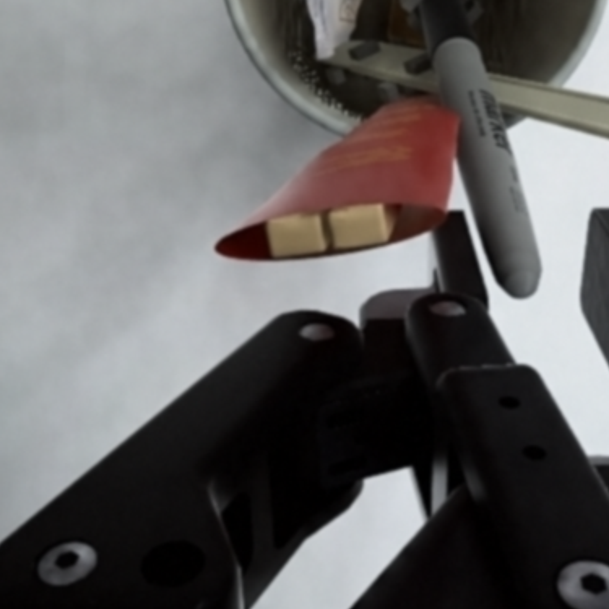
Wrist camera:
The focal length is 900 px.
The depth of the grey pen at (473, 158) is 172 mm.
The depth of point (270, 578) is 117 mm.
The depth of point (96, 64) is 318 mm.
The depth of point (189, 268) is 326 mm.
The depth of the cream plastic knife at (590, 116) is 177 mm.
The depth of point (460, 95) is 190 mm.
